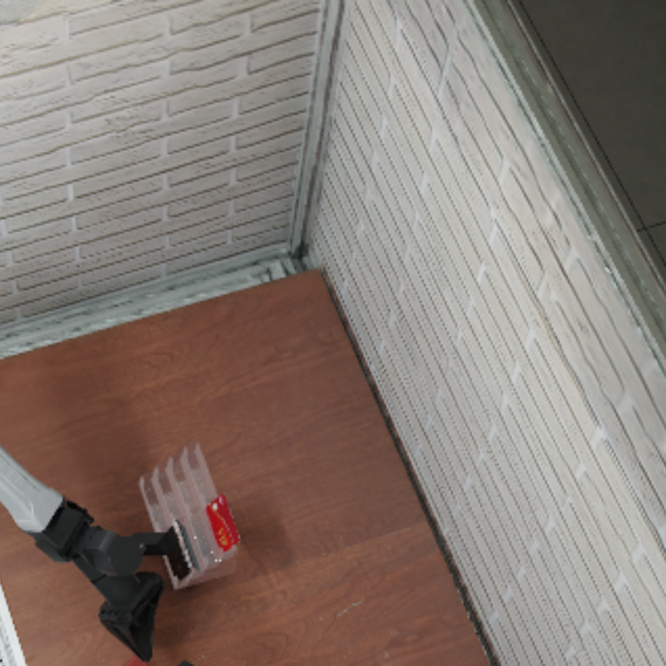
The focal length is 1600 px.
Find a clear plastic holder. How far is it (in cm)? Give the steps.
Position in the image: (184, 495)
Edges: (168, 461), (209, 580)
Size in pixels = √((209 - 168)² + (580 - 461)²) = 126 px
Actual size ≈ 20.5 cm
Depth = focal length × actual size / size in pixels = 1600 × 20.5 / 126 = 260.3 cm
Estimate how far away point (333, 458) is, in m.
2.676
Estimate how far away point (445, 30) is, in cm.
199.1
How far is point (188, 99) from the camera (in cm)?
240.2
